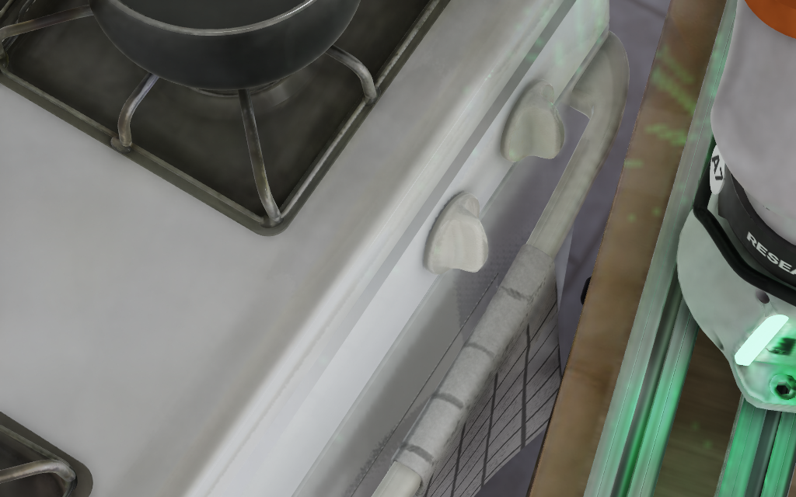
**Would the stove knob at pixel <459, 247> go between two walls 0.06 metres apart? (yes/no)**
yes

**So how far away from us is the stove knob at pixel <459, 247> in this picture? Measure in m. No need to be exact.**
1.3

